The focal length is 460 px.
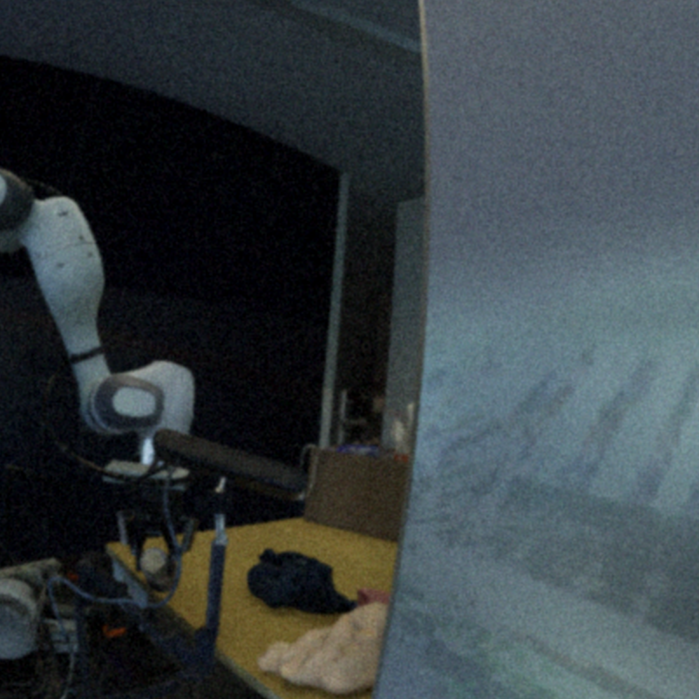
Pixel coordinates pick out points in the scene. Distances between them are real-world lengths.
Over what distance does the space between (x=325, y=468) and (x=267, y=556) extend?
1.991 ft

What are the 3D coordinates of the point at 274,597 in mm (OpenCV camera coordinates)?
(-142, 482, 804)

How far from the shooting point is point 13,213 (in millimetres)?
544

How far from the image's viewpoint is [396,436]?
1.638 meters

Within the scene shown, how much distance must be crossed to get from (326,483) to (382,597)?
684 millimetres

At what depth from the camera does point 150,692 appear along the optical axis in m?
0.486

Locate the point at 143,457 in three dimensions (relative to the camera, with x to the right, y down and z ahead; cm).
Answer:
(-32.6, 16.3, 66.7)

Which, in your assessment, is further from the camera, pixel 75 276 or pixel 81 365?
pixel 81 365

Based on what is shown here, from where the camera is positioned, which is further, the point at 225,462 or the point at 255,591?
the point at 255,591

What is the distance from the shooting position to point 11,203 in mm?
535

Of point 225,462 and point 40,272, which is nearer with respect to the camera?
point 225,462

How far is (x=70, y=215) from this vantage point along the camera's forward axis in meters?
0.620

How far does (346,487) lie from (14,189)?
4.197 feet

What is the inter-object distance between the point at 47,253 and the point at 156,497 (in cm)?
42.3

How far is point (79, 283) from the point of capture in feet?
2.032

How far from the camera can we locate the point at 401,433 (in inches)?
63.86

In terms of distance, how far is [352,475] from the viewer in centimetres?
148.1

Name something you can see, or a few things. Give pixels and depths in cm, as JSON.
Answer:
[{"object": "cream cloth", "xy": [330, 668], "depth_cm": 55.6}]
